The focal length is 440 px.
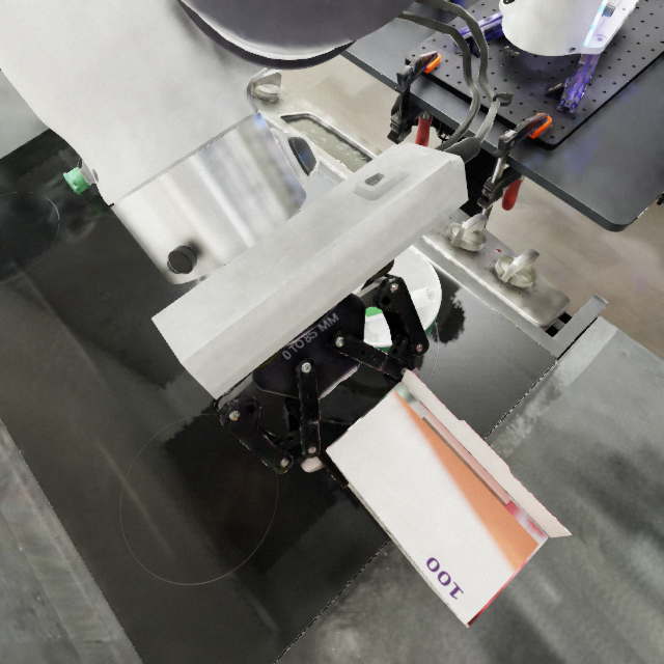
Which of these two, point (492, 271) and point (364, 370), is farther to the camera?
point (492, 271)

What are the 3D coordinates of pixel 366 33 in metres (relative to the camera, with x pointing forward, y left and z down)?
(0.127, -0.010, -0.085)

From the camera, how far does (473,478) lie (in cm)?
26.5

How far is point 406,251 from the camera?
47.0cm

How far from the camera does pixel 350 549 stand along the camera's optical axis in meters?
0.437

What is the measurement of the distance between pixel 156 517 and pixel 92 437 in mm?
122

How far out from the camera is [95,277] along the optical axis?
0.595 meters

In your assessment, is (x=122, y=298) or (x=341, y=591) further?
(x=122, y=298)

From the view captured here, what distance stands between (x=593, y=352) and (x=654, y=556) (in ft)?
0.680

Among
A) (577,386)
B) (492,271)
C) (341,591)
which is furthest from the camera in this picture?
(492,271)

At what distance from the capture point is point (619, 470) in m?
0.452

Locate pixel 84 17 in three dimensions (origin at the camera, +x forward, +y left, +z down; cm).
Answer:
(16.1, 8.9, -11.4)

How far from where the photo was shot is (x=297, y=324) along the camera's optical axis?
167mm

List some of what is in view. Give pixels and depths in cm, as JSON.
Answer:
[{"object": "stove knob", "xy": [516, 274], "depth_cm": 54.0}, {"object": "sweetener box", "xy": [480, 554], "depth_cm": 24.9}]

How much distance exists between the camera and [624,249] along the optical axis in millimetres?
1590

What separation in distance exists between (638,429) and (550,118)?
463 mm

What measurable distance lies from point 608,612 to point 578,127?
637 millimetres

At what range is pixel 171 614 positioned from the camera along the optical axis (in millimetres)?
427
